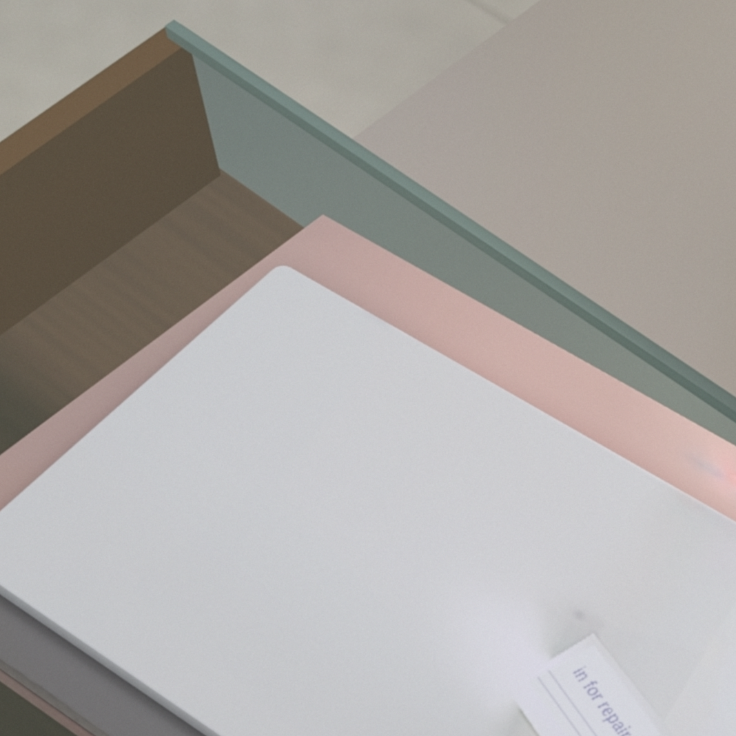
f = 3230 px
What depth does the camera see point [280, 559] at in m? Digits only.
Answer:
1.30
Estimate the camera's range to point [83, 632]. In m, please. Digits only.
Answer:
1.29
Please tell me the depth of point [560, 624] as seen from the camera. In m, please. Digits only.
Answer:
1.26
